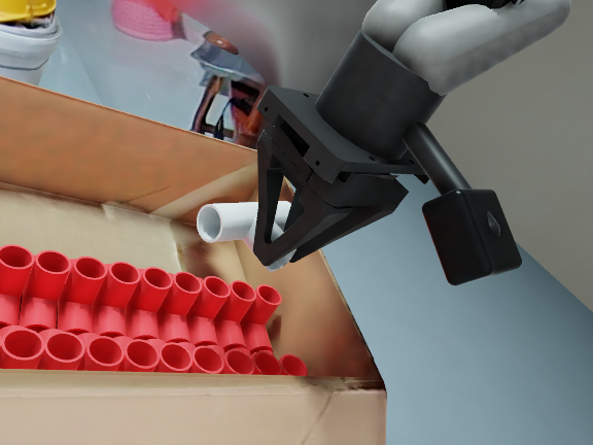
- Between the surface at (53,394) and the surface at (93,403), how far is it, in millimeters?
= 18
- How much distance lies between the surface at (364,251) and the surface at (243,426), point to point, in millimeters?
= 1864
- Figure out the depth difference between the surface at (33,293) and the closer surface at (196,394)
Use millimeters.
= 93
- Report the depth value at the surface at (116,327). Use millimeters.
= 394
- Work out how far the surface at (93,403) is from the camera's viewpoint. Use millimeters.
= 252
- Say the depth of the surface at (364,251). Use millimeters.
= 2138
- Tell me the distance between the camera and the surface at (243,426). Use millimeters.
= 295
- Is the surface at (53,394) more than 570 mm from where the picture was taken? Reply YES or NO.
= NO
